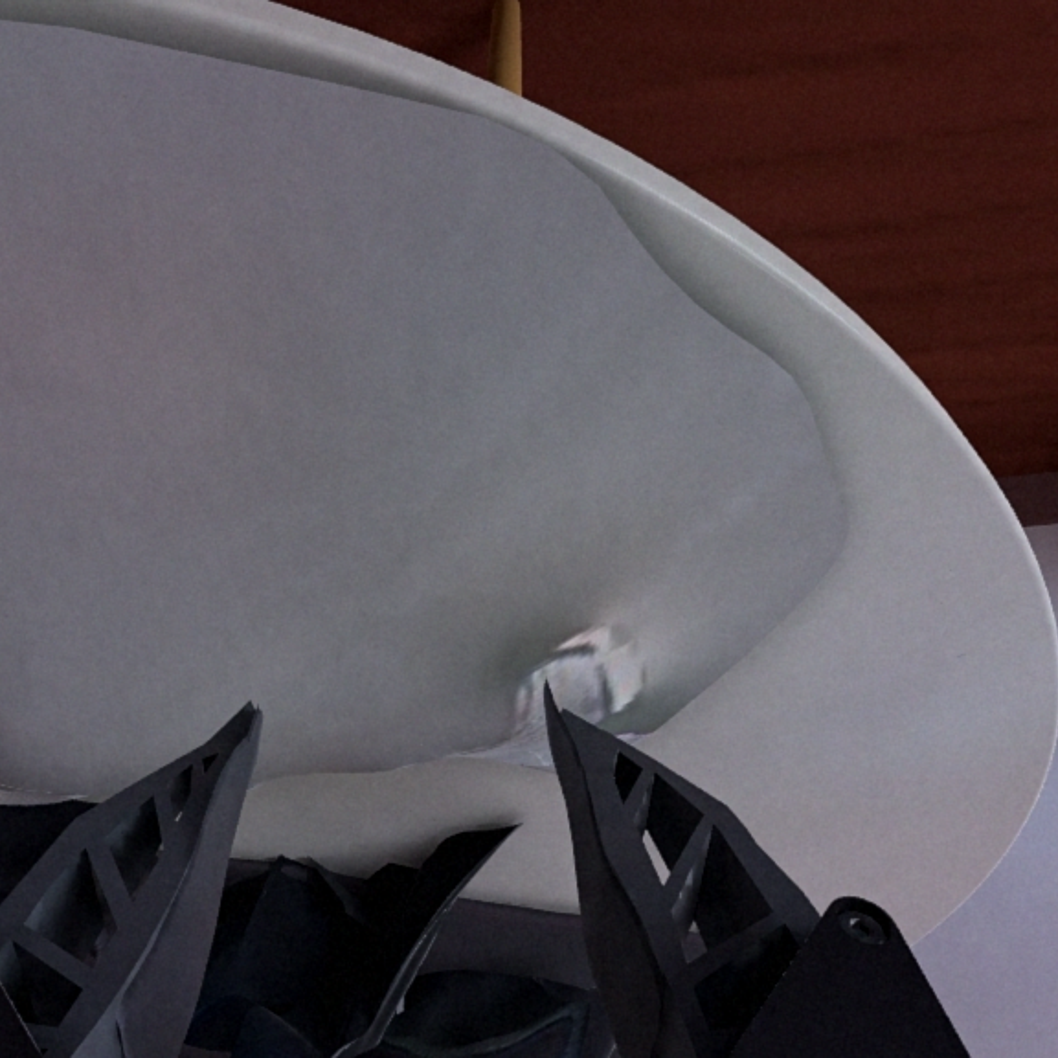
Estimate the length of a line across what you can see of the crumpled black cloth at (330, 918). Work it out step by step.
Real size: about 7.9 cm
Opposite edges: (266, 877), (415, 973)
Apparent size = sqrt((415 - 266)^2 + (973 - 877)^2) = 177 px
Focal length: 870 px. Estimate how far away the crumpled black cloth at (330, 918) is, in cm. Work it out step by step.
Depth = focal length * real size / apparent size = 870 * 7.9 / 177 = 38.8 cm
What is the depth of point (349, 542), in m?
0.232
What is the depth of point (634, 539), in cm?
24.0
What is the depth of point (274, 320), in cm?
19.3
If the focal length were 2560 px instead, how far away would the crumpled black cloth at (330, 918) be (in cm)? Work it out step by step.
Depth = focal length * real size / apparent size = 2560 * 7.9 / 177 = 114.3 cm
